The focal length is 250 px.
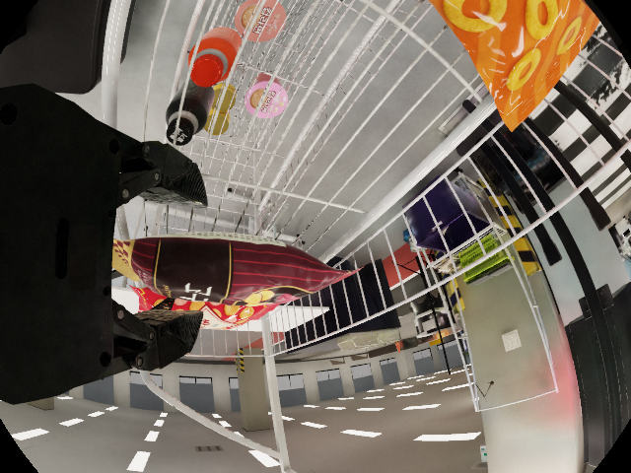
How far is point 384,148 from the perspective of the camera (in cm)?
125.0

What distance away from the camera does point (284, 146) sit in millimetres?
1164

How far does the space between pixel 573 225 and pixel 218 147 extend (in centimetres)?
217.9

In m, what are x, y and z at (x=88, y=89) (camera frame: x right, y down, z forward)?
(-0.675, -0.438, 0.431)

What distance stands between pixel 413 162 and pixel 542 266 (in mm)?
1175

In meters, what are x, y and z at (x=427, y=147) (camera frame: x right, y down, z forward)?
(0.635, -0.506, 1.265)

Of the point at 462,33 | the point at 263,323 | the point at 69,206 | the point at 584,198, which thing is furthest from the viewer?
the point at 584,198

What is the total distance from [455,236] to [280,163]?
1293mm

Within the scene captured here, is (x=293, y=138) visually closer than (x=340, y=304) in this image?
Yes

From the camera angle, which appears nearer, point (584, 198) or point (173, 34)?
point (173, 34)

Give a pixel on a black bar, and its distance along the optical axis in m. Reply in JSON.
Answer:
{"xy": [556, 87], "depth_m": 0.681}

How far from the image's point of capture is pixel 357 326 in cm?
188.1

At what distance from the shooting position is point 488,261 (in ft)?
4.068

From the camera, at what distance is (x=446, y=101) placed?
0.999 meters

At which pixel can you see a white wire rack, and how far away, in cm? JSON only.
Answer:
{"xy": [373, 214], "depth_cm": 25.1}

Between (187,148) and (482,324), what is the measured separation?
81.14 inches

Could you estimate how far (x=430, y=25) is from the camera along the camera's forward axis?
0.671m

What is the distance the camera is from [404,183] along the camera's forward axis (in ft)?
0.711

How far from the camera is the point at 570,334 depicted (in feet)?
1.846
